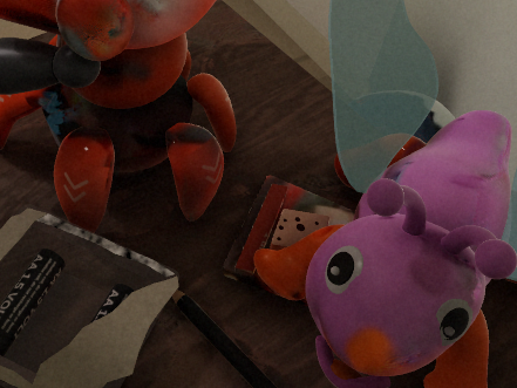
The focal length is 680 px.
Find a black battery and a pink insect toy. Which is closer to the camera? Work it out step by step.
Black battery: at (22, 297), depth ≈ 29.2 cm
Pink insect toy: at (429, 239), depth ≈ 23.9 cm
Comparison: 23.9 < 29.2
Closer to the camera: pink insect toy
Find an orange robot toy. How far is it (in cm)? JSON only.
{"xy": [121, 61], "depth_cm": 29.3}
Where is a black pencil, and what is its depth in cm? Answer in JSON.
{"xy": [246, 368], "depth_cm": 29.2}
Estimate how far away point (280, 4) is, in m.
1.623
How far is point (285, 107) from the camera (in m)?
0.416
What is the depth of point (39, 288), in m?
0.298
